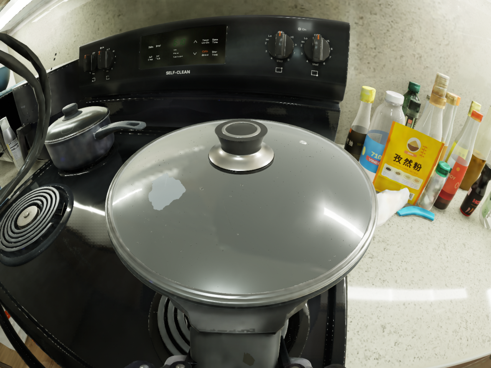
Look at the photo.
From the viewpoint of this photo, the large glass lid @ (216, 197) is 17.1 cm away.
The large glass lid @ (216, 197) is positioned to the gripper's left.
